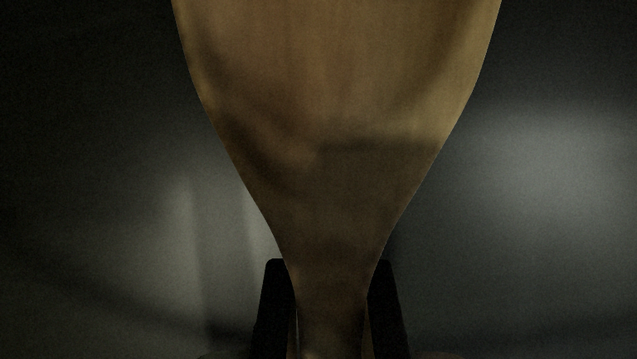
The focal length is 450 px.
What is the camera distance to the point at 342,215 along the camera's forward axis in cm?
8.1

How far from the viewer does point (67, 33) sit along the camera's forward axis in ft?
0.432

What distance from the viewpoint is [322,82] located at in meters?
0.072

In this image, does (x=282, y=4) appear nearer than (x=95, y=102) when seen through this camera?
Yes

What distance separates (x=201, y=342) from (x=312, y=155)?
13.7 centimetres

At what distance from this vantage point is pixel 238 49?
0.225ft

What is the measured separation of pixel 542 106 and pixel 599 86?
0.056 feet

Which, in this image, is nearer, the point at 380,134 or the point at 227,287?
the point at 380,134

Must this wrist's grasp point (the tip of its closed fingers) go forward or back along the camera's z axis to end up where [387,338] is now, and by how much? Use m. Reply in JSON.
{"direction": "back", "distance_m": 0.029}

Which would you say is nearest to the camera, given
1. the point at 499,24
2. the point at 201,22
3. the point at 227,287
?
the point at 201,22

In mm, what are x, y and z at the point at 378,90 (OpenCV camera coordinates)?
(9, -14, 71)

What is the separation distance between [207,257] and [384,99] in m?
0.115

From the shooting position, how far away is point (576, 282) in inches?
6.72

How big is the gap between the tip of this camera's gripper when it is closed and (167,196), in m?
0.071

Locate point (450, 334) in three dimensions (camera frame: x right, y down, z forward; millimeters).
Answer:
(53, 62, 182)

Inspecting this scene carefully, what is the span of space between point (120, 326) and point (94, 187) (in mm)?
62

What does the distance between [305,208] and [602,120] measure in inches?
4.47

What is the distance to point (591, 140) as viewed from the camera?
146 mm

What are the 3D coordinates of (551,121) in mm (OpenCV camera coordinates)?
(73, -18, 143)

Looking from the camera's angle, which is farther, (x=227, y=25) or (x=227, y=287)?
(x=227, y=287)

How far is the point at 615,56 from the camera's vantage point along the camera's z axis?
5.30 inches

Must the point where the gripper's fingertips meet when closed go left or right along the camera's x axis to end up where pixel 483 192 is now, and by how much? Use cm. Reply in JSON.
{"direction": "right", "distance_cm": 5.4}

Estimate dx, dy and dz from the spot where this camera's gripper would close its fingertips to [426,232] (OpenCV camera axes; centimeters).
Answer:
(3.6, -0.9, 4.8)

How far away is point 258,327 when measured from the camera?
0.087 m

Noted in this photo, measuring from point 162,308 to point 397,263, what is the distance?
0.092 m

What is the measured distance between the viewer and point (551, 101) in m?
0.140

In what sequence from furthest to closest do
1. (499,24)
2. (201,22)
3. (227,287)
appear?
(227,287) → (499,24) → (201,22)
